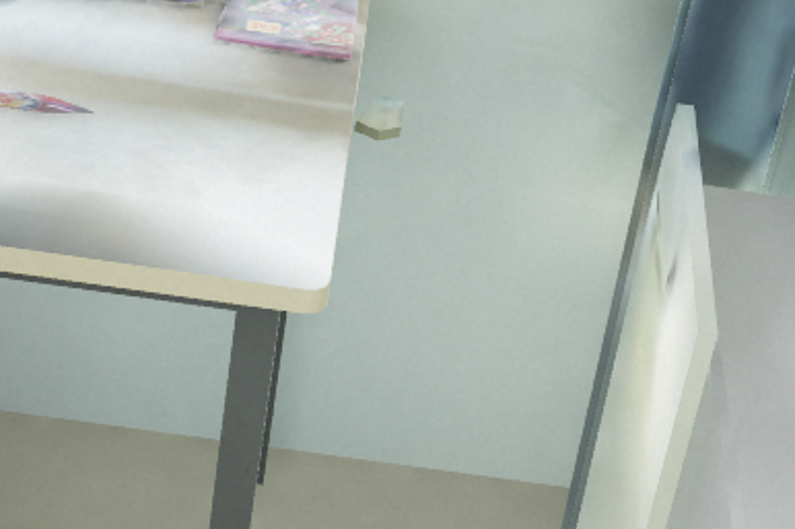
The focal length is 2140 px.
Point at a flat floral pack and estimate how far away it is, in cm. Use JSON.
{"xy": [281, 11], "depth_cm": 236.1}
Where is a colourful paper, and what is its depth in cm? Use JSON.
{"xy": [38, 101], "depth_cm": 211.2}
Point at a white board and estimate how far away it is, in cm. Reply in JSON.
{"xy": [680, 270], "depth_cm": 226.7}
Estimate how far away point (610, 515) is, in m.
2.505
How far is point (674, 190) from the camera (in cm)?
237.8
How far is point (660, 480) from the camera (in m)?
2.221
